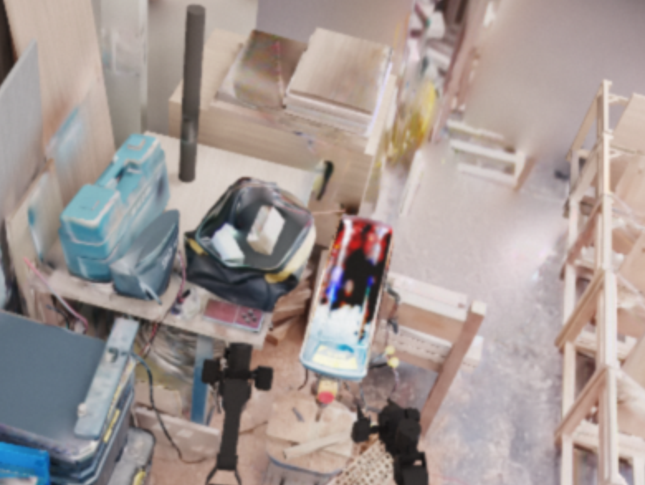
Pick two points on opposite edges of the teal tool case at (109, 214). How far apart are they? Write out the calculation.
Physical span ≈ 48.1 cm
Opposite edges: (69, 274), (159, 140)
Span in pixels = √((159 − 69)² + (274 − 140)²) = 161 px
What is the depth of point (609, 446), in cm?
253.1
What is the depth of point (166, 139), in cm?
284.4
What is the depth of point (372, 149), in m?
2.81
